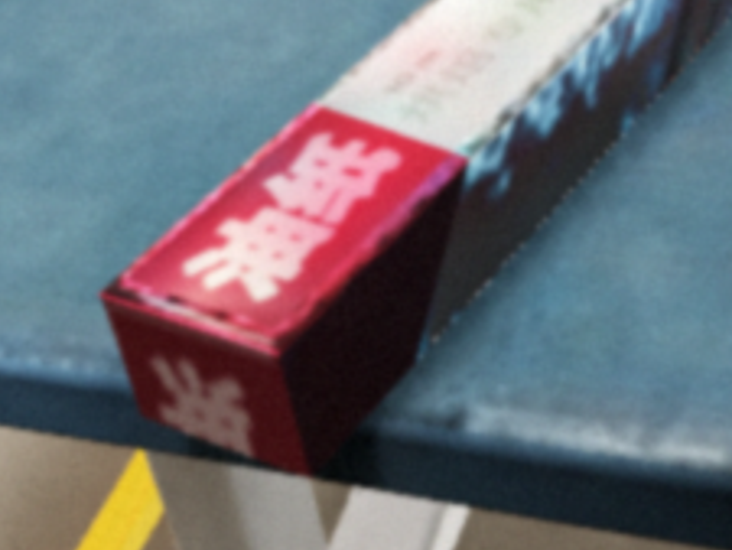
- further back: the spot at pixel 82,8 or the spot at pixel 307,239: The spot at pixel 82,8
- measured depth of the spot at pixel 388,405: 0.402 m
- Distance (the spot at pixel 671,89, the spot at pixel 82,8): 0.180 m
- the spot at pixel 567,1 z-depth: 0.436 m
- the spot at pixel 151,115–the spot at pixel 76,34 distance: 0.051 m
- the spot at pixel 671,89 camera depth: 0.469 m
- camera range to the spot at pixel 151,115: 0.495 m
